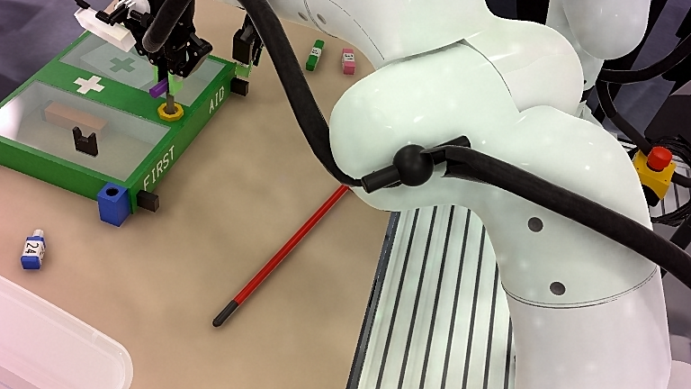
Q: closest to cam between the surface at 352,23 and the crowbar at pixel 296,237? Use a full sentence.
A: For the surface at 352,23 versus the crowbar at pixel 296,237, closer to the camera is the surface at 352,23.
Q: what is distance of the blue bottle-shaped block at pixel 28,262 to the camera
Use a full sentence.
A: In camera coordinates, the blue bottle-shaped block at pixel 28,262 has a depth of 85.4 centimetres.
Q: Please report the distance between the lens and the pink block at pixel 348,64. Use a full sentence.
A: The pink block at pixel 348,64 lies at roughly 123.4 centimetres from the camera.
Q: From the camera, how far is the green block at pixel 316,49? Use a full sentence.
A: In this image, the depth of the green block at pixel 316,49 is roughly 125.5 centimetres.
